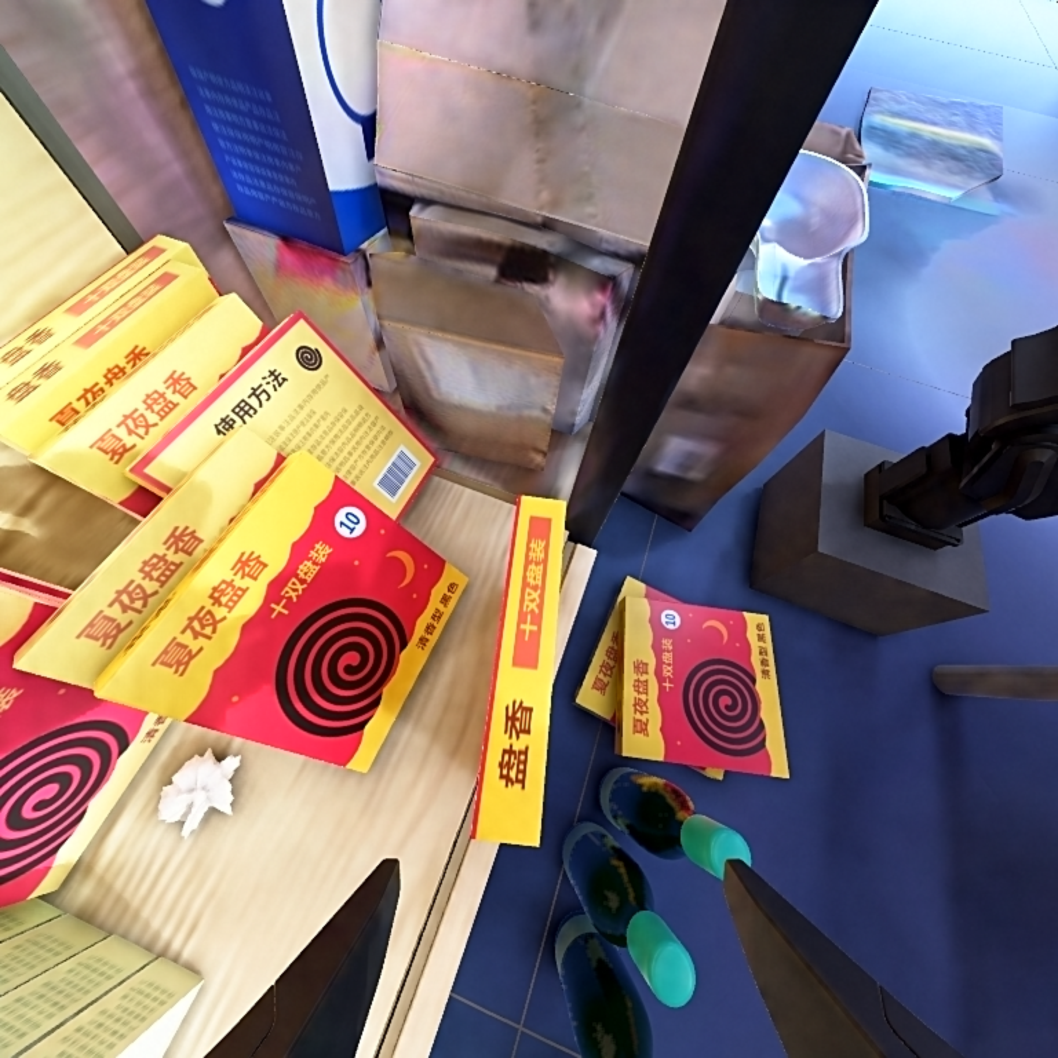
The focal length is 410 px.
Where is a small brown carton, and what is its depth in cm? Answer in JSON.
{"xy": [478, 369], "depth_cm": 26.8}
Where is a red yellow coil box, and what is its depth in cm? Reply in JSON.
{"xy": [525, 591], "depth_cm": 17.1}
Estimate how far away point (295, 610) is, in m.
0.212
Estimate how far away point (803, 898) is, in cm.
32.9
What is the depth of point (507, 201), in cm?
25.2
